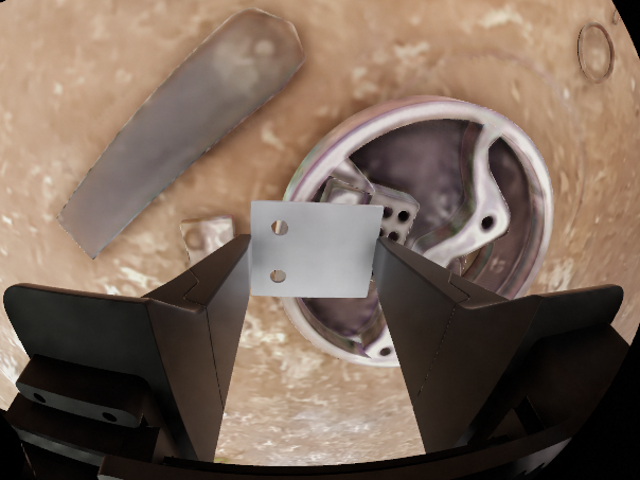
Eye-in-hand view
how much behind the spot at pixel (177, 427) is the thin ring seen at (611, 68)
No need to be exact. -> 8 cm.
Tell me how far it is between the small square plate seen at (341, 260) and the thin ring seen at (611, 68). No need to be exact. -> 20 cm.
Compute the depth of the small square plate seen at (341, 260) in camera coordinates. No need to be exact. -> 12 cm.
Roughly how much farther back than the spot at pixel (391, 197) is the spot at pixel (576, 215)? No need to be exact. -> 4 cm.
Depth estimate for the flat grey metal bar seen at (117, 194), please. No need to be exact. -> 14 cm.
